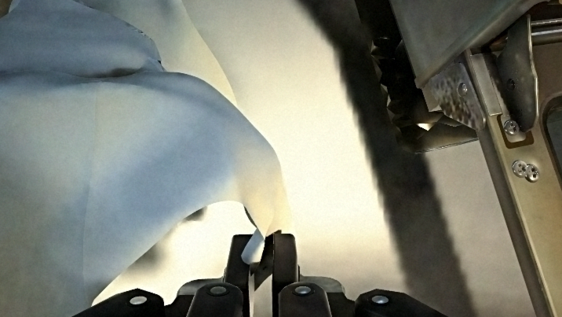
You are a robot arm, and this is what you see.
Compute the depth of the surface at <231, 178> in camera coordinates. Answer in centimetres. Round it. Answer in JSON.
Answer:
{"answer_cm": 14}
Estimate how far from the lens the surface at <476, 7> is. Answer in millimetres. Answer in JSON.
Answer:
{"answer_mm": 226}
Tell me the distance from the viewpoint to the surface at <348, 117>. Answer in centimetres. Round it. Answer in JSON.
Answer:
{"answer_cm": 30}
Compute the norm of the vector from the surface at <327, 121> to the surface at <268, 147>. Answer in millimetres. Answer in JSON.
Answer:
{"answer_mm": 137}
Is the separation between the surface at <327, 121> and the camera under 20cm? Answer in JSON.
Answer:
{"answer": false}
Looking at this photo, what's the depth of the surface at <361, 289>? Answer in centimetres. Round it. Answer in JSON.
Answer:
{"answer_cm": 28}
